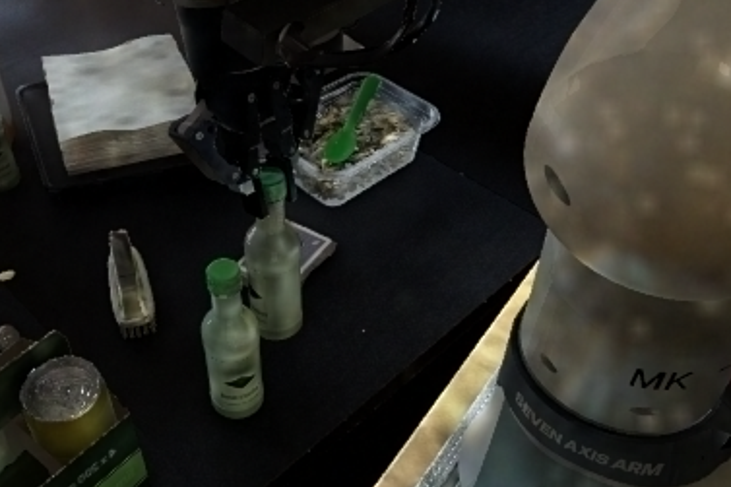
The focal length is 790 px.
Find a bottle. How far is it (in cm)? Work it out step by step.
Location: (243, 398)
Edges: (205, 357), (259, 349)
Size in the image = √((259 - 205)² + (357 - 349)²) = 55 px
Actual size ≈ 4.5 cm
Depth = focal length × actual size / size in the image = 790 × 4.5 / 55 = 64.6 cm
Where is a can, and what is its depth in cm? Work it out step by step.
Location: (74, 404)
Edges: (36, 368), (95, 440)
Size in the image = √((95 - 36)² + (440 - 368)²) = 93 px
Actual size ≈ 6.5 cm
Depth = focal length × actual size / size in the image = 790 × 6.5 / 93 = 55.2 cm
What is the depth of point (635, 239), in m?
0.25
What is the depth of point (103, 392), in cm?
55.1
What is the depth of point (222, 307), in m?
0.61
